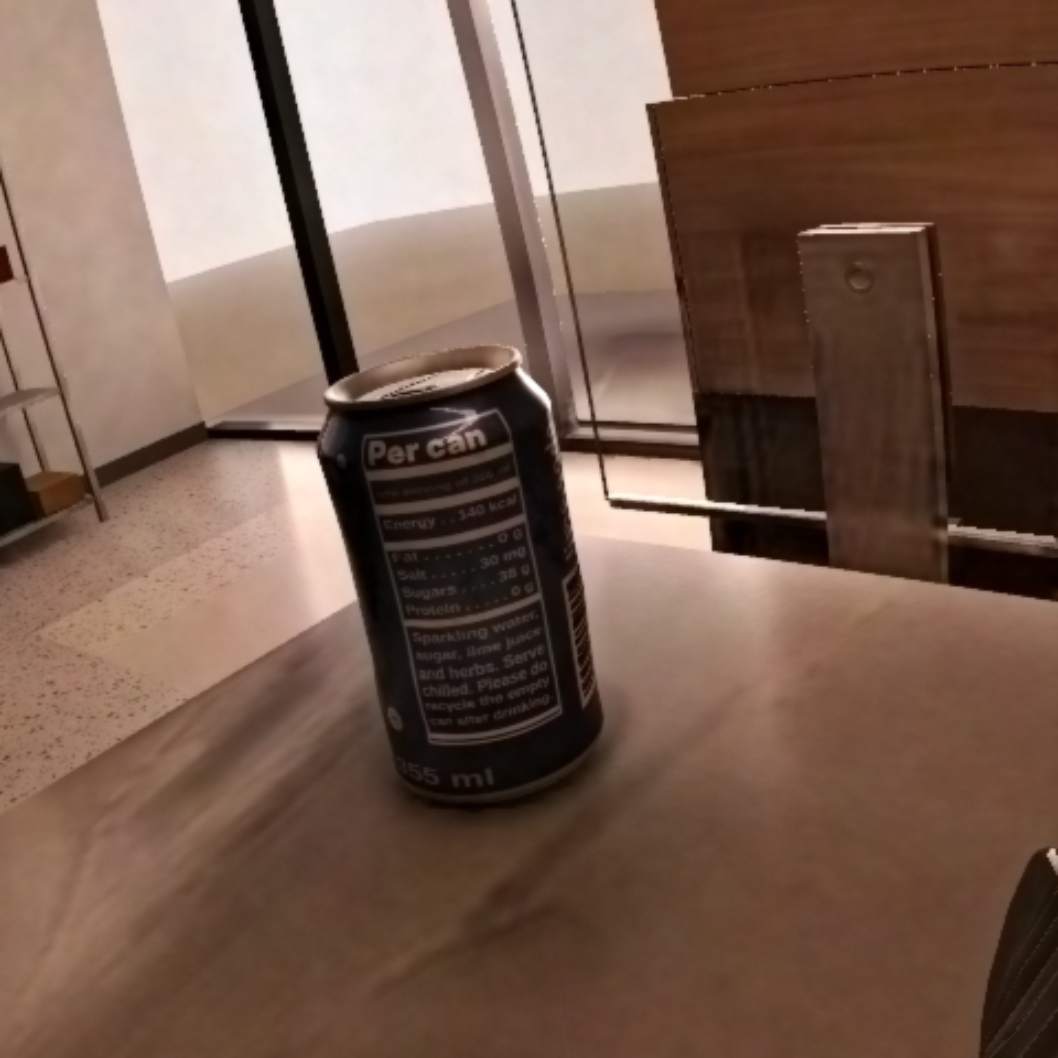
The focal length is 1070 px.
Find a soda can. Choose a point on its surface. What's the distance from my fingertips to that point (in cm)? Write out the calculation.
Where the fingertips would meet: pixel (421, 868), depth ≈ 12.1 cm
Soda can: pixel (525, 715), depth ≈ 29.3 cm
Ahead = object depth - fingertip depth = 29.3 - 12.1 = 17.2 cm
Right of the fingertips ≈ 2.3 cm
Down from the fingertips ≈ -0.3 cm
Straight-line distance = √(ahead² + right² + down²) = √(17.2² + 2.3² + (-0.3)²) = 17.4 cm
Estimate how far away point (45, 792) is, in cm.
36.6
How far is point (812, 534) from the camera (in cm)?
92.8
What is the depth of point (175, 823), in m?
0.331
